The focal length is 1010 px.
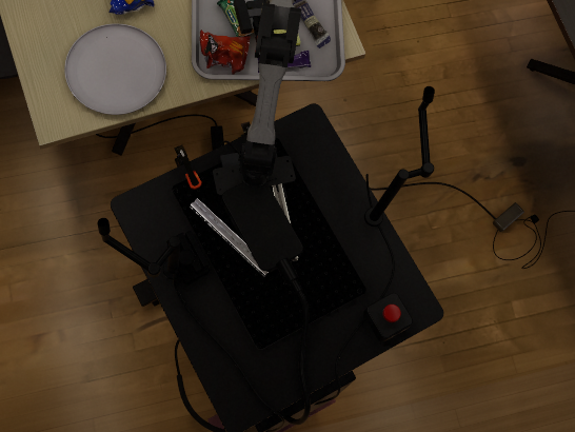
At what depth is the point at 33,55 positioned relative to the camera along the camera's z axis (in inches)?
105.01

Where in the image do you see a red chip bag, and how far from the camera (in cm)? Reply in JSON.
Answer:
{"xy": [213, 50], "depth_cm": 263.3}

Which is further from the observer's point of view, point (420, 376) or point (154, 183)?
point (420, 376)

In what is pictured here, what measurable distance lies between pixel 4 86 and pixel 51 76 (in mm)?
799

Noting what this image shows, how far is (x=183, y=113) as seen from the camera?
3.427 meters

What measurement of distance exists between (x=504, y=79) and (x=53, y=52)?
1.682m

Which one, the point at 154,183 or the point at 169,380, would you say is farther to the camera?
the point at 169,380

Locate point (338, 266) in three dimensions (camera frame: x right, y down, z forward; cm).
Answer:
(12.5, 12.2, 249.8)

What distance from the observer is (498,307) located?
3356 mm

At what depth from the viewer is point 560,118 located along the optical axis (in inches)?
141.09

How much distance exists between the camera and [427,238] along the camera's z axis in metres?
3.397

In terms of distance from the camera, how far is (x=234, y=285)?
245.4cm

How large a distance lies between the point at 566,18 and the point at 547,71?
28.14 inches

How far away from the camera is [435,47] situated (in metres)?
3.610

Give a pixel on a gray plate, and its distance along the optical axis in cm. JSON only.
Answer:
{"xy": [121, 79], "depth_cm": 266.7}

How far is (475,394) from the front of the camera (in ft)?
10.709

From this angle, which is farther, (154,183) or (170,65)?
(170,65)

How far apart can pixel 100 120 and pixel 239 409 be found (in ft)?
2.717

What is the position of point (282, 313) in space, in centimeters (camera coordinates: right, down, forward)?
(-1.1, 23.2, 244.7)
